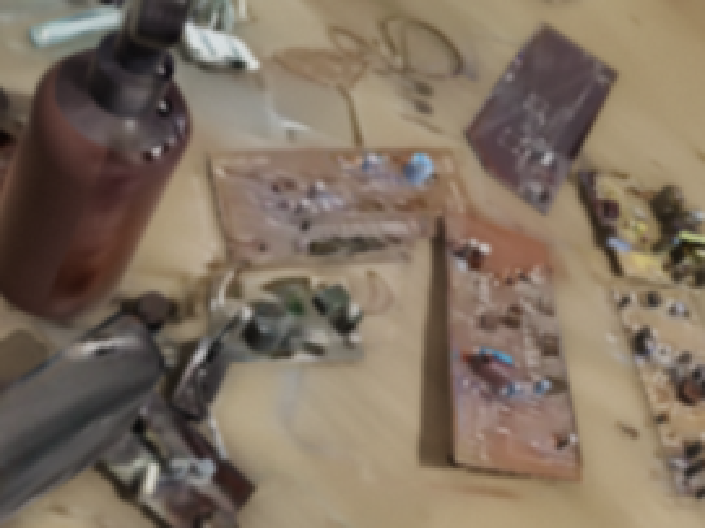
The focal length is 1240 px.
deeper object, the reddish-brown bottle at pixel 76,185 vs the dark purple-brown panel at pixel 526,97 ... The dark purple-brown panel.
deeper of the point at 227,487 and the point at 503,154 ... The point at 503,154.
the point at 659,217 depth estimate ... 29 in.
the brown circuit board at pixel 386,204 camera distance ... 26 in.
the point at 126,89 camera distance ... 18 in.
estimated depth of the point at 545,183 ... 28 in.
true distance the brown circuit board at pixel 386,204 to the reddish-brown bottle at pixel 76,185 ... 9 in.
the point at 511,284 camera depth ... 26 in.
